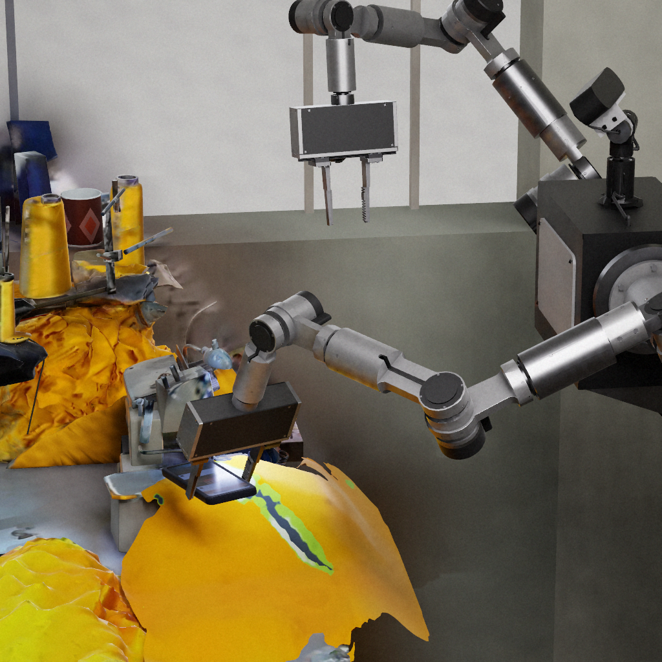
Given pixel [102, 657] and the thread stand at [53, 305], return the one closer to the camera.

Pixel [102, 657] is closer to the camera.

Give me the range from the camera to pixel [599, 77]. In feet, please.

It's roughly 11.2 feet from the lens.

The black phone at [210, 490] closer than 5 feet to the lens? (Y/N)

N.

Compute the depth of the yellow thread cone at [44, 235] in camera coordinates. In feet, please.

Looks like 13.0 feet.

